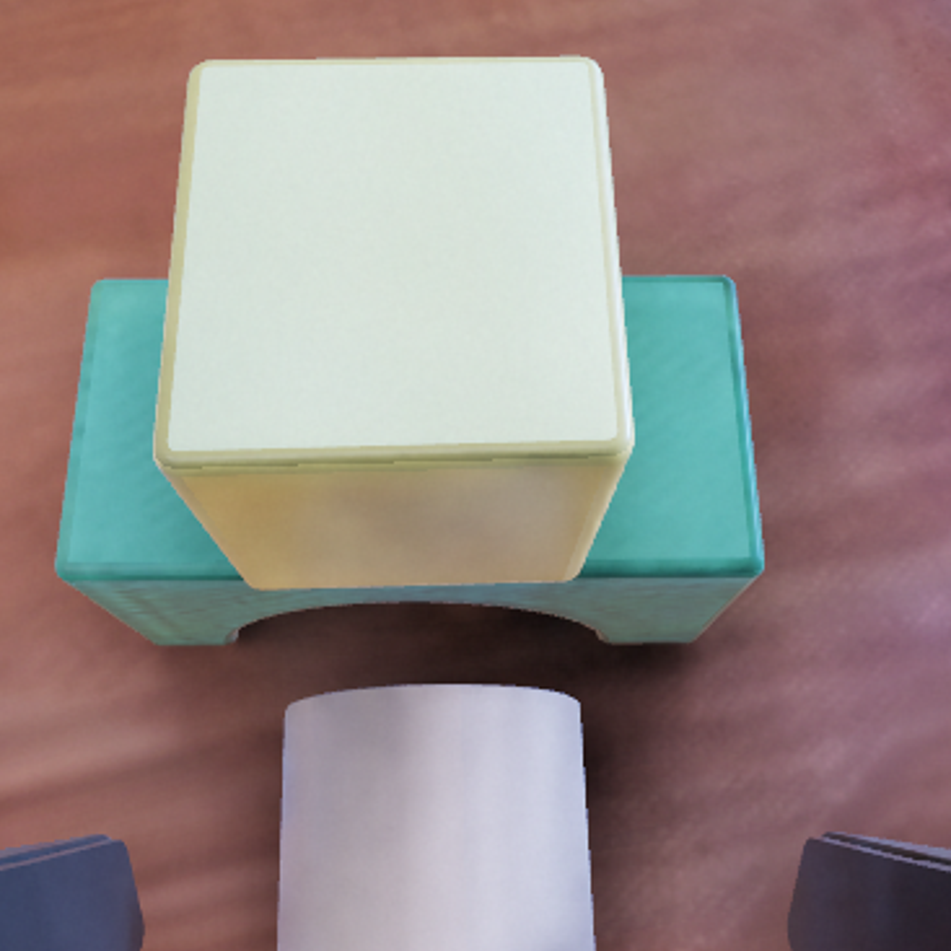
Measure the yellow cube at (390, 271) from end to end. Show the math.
True size ≈ 3.8 cm
Opposite edges: (388, 59), (395, 585)
Apparent size = √((395 - 388)² + (585 - 59)²) = 526 px
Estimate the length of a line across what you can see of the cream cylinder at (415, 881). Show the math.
True size ≈ 2.7 cm
Opposite edges: (279, 881), (590, 881)
Apparent size = 590 - 279 = 311 px
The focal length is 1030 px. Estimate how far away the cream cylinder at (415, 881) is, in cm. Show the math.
Distance = focal length · true size / apparent size = 1030 · 2.7 / 311 = 8.9 cm
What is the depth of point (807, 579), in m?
0.12
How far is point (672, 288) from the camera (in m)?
0.10
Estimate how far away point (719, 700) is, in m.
0.12
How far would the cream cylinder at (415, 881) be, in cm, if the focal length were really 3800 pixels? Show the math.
Distance = focal length · true size / apparent size = 3800 · 2.7 / 311 = 33.0 cm
